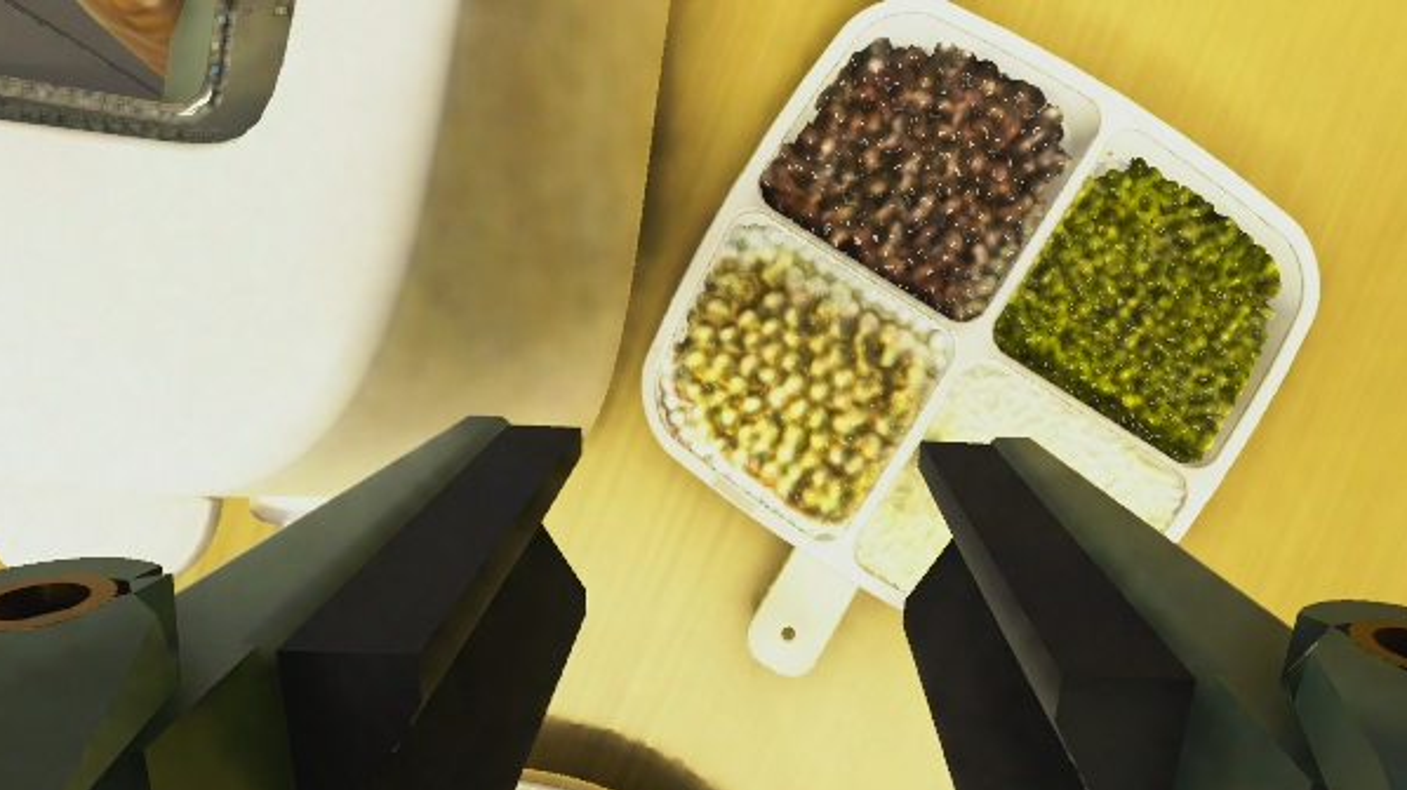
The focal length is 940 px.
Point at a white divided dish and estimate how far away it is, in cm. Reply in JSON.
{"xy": [810, 584], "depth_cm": 27.9}
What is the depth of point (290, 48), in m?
0.125
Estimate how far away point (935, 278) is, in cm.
27.4
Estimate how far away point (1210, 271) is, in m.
0.279
